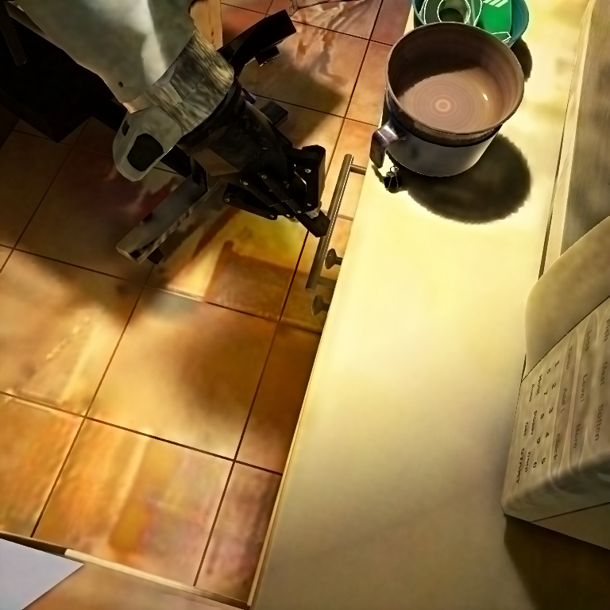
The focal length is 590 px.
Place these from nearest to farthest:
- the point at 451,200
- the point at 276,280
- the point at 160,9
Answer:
the point at 160,9 < the point at 451,200 < the point at 276,280

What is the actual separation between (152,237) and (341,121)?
2.354ft

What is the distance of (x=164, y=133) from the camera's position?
475 millimetres

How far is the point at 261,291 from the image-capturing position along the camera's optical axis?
1.519 meters

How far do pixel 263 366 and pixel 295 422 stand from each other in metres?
0.159

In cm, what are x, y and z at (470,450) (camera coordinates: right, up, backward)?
(12.2, -10.8, -43.3)

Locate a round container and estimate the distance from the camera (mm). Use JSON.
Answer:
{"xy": [452, 100], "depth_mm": 531}

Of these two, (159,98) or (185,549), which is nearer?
(159,98)

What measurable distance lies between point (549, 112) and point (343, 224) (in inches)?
41.24

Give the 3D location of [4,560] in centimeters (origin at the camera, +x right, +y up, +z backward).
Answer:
(-4.9, -4.2, -9.6)

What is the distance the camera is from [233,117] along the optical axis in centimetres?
49.3

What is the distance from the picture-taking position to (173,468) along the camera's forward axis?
1.311 meters

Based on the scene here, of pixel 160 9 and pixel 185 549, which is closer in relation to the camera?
pixel 160 9

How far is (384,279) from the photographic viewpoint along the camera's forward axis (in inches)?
19.35

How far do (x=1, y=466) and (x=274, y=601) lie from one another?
1.123 meters

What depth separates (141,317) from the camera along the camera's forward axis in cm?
146.4

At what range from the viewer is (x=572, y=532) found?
1.234ft

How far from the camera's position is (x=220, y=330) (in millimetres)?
1463
